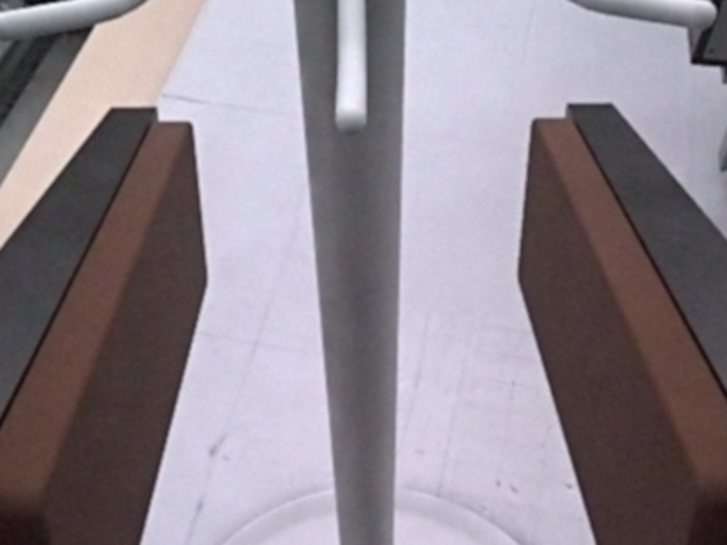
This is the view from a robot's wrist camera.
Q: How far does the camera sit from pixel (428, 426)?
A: roughly 55.6 cm
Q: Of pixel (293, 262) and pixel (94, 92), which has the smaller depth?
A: pixel (293, 262)
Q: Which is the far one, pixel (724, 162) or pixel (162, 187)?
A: pixel (724, 162)
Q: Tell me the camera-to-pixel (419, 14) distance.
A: roughly 79.2 cm
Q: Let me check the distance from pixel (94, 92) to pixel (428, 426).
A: roughly 39.1 cm
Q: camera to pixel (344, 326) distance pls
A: roughly 22.0 cm
